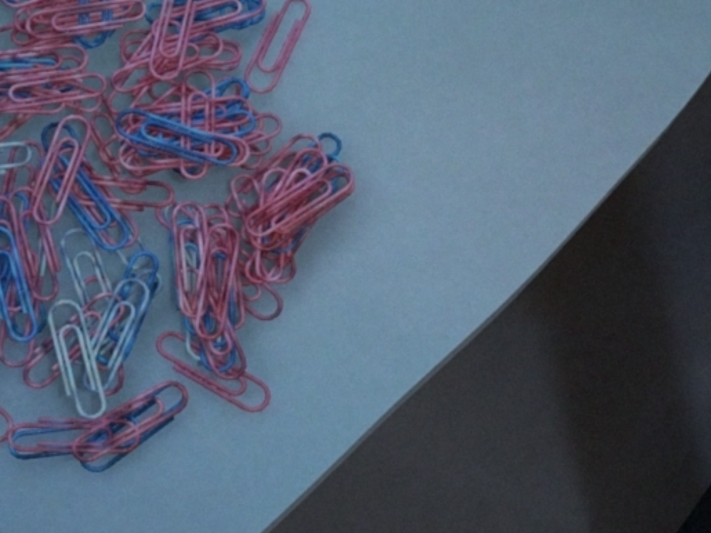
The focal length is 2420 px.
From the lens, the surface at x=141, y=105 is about 23.9 in away.
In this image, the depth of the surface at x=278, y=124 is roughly 23.8 in.
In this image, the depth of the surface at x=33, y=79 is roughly 23.6 in.
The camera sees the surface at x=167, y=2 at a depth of 24.5 in.
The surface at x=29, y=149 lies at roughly 23.3 in from the camera.
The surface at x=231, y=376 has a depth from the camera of 22.6 in.
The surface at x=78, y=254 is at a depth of 23.2 in.
